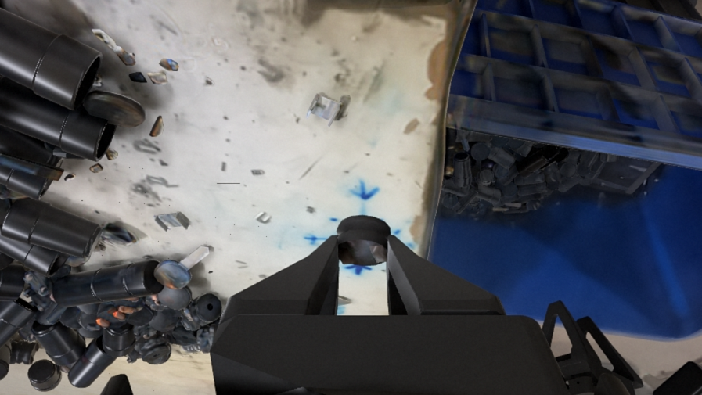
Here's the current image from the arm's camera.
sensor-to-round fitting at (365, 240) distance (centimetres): 16.8
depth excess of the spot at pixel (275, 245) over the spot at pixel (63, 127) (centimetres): 9.5
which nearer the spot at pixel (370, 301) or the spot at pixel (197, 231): spot at pixel (197, 231)
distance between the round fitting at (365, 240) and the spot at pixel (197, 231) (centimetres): 15.5
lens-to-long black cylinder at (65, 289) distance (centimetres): 32.3
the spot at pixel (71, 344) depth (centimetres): 38.6
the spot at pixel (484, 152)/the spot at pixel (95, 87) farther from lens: spot at pixel (484, 152)
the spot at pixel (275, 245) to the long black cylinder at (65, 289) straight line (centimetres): 15.0
